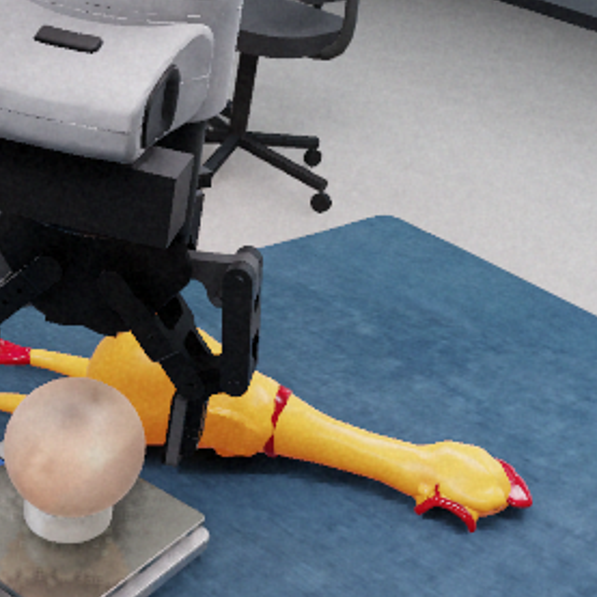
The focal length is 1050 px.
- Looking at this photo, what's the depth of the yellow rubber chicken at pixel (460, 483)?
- 57.5 cm
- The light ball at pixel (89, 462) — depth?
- 44.8 cm
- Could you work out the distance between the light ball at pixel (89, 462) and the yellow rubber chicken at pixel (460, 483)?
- 22.1 cm
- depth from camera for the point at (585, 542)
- 58.0 cm
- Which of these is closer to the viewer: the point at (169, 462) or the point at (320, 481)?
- the point at (169, 462)
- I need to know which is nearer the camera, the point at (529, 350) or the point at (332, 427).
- the point at (332, 427)
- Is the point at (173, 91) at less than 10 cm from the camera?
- no
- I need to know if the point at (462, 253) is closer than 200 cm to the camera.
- yes
